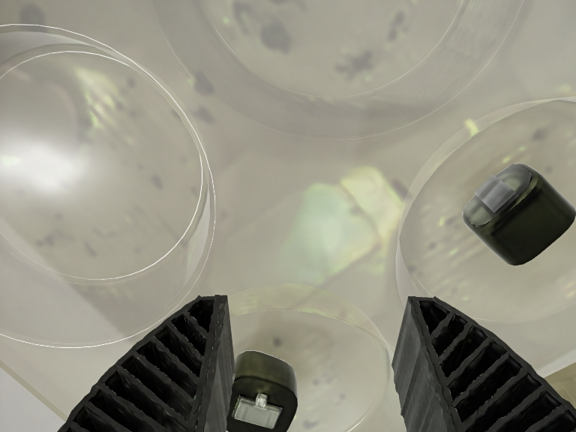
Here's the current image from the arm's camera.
- the spot at (231, 418) L/R of the jaws: Left.
- the spot at (518, 261) L/R of the jaws: Right.
- the spot at (277, 380) L/R of the jaws: Left.
- the spot at (231, 418) depth (from camera): 7.9 inches.
